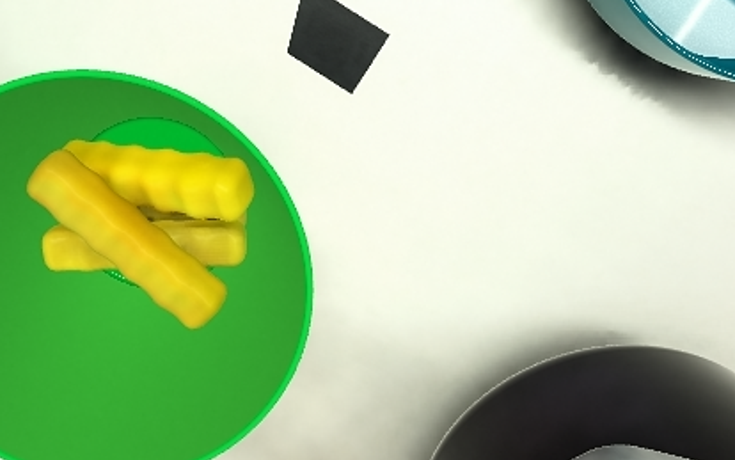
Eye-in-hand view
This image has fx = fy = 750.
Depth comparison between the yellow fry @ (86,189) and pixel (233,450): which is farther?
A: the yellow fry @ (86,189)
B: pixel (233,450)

B

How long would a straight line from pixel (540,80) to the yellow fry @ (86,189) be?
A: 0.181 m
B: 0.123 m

B

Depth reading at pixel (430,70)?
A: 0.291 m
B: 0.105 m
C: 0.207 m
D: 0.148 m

C

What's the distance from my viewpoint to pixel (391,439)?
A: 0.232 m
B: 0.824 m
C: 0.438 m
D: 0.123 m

A

